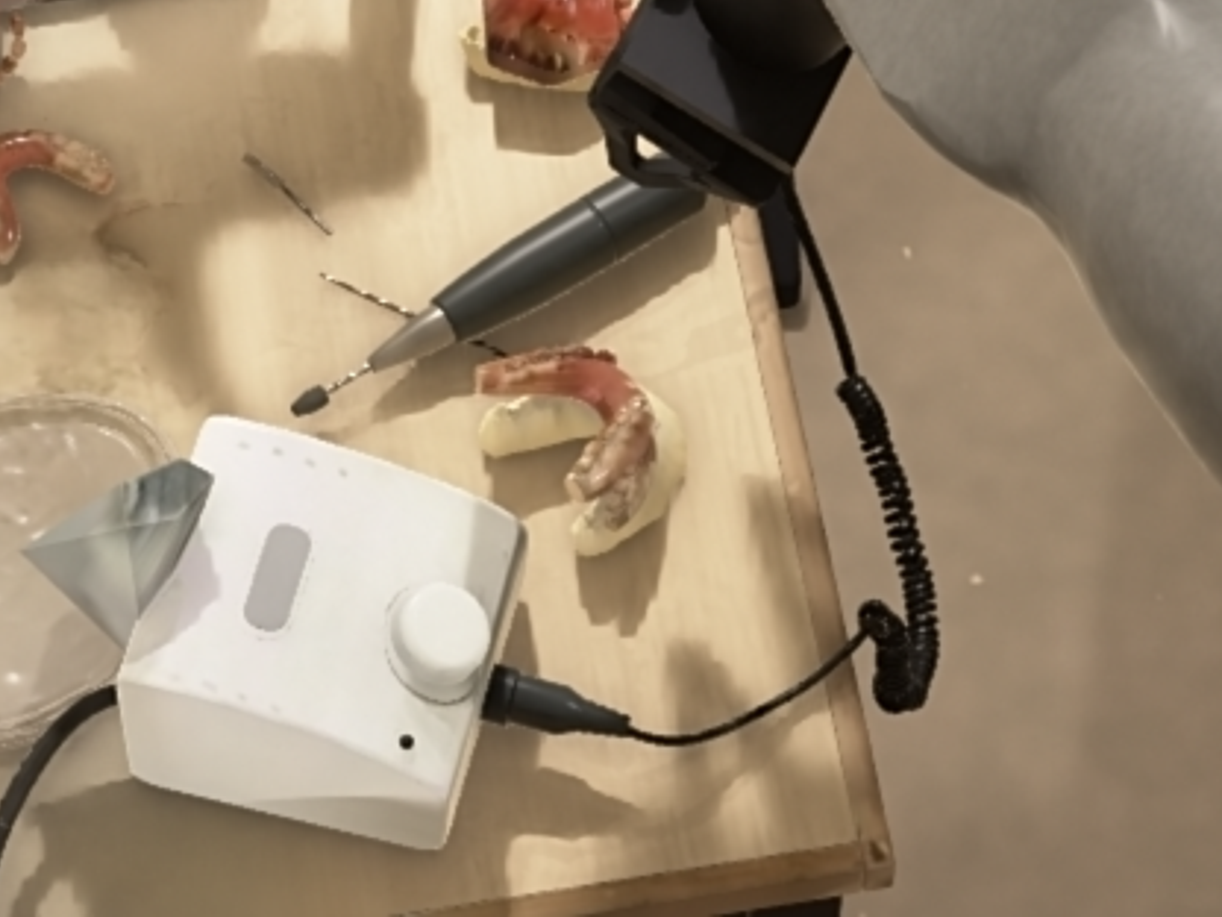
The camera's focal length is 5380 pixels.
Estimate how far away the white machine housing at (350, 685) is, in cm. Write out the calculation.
Actual span ≈ 15.6 cm
Edge pixels: (199, 435), (445, 842)
Apparent span = sqrt((445 - 199)^2 + (842 - 435)^2) = 476 px
Distance = focal length * actual span / apparent span = 5380 * 15.6 / 476 = 176.3 cm
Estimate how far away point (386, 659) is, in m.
1.750
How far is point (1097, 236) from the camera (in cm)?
143.2
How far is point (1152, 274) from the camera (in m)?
1.404
